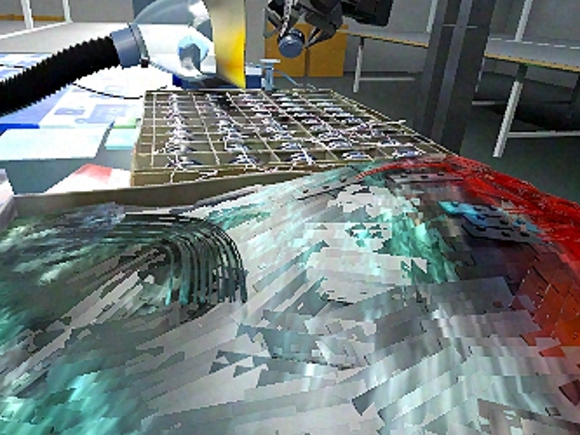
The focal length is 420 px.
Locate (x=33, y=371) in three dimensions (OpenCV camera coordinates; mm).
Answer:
(-122, 73, 192)

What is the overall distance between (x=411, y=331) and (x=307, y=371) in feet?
0.173

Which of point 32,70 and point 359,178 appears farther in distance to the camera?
point 32,70

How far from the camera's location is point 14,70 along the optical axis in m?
1.243

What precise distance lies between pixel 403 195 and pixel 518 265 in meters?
0.084

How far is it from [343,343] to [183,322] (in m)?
0.081

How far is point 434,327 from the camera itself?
0.649 ft

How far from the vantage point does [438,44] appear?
1.184 metres

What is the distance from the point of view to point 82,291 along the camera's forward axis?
244mm

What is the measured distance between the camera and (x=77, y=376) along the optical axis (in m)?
0.185

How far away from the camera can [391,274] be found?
0.228 metres

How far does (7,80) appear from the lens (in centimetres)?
60.9

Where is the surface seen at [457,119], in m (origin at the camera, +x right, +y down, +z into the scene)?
(0.465, -0.277, 1.201)

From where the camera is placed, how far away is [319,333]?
0.197m

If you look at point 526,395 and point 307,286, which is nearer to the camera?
point 526,395

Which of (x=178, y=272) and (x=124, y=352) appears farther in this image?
(x=178, y=272)

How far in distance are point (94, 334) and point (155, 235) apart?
73mm
